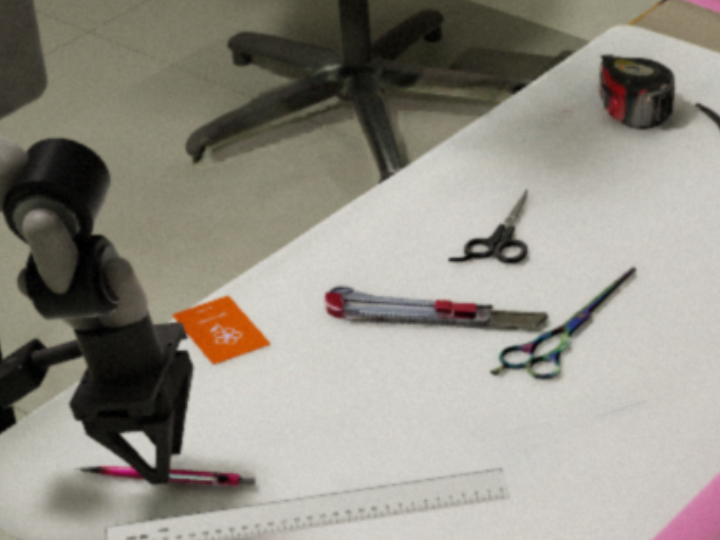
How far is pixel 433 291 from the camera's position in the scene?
1.880 meters

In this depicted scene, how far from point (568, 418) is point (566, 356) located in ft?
0.275

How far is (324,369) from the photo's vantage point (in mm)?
1796

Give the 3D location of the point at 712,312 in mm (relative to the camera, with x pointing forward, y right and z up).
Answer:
(1828, 305, -36)

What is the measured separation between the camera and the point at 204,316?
1.867m

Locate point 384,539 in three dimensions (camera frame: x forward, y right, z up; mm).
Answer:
(1612, 18, -204)

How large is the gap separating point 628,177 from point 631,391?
0.334m

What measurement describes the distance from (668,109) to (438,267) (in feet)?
1.083

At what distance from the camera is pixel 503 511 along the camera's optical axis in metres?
1.629

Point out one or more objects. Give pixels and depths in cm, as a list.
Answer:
- clear ruler [125, 533]: 163.4 cm

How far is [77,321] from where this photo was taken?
1.582 meters

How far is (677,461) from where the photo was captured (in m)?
1.664

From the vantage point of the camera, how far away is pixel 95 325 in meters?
1.588

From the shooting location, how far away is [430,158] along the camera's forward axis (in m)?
2.073
